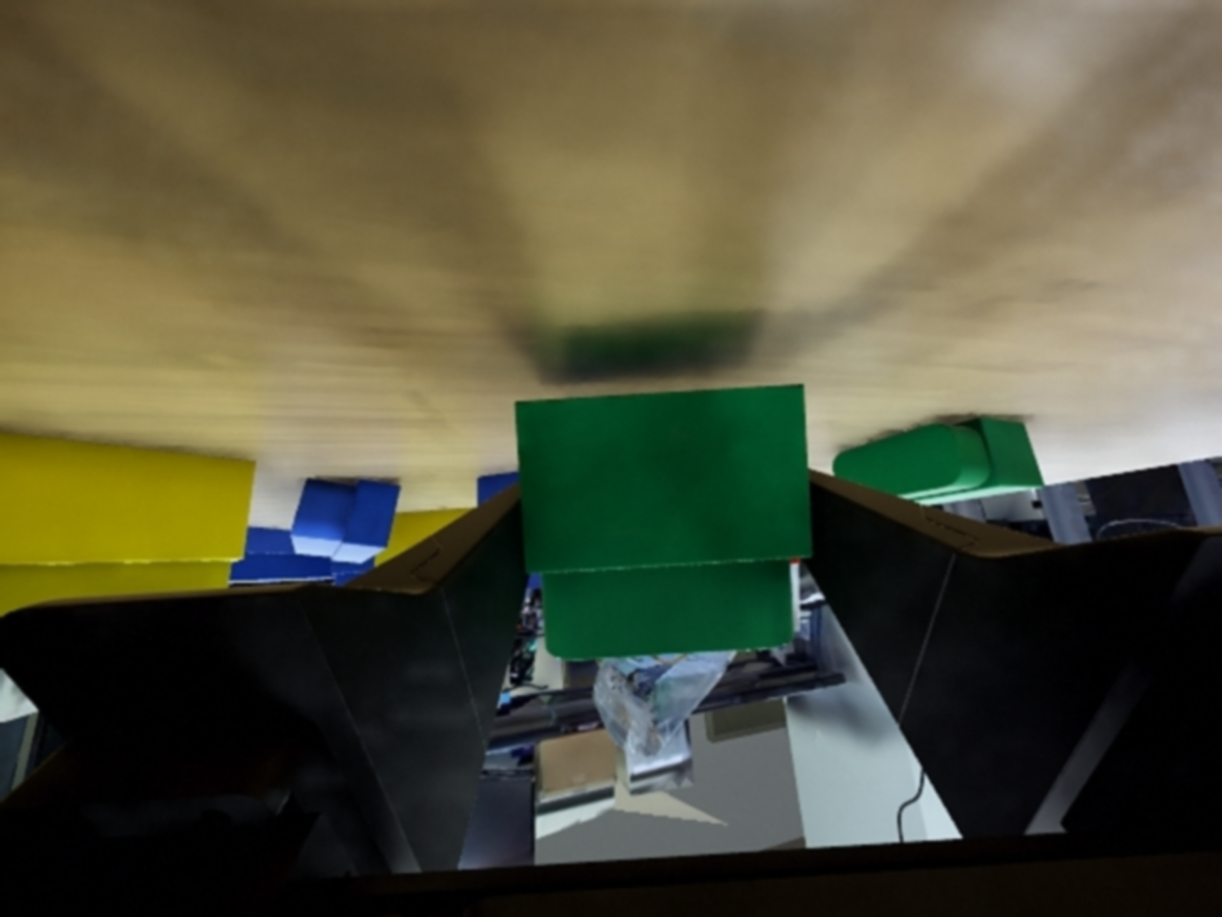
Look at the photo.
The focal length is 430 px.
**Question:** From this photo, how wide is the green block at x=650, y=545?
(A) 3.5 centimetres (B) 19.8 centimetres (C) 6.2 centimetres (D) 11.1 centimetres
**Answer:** (C)

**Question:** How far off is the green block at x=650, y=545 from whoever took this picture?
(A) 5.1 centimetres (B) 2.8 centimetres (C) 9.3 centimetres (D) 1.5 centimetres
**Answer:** (C)

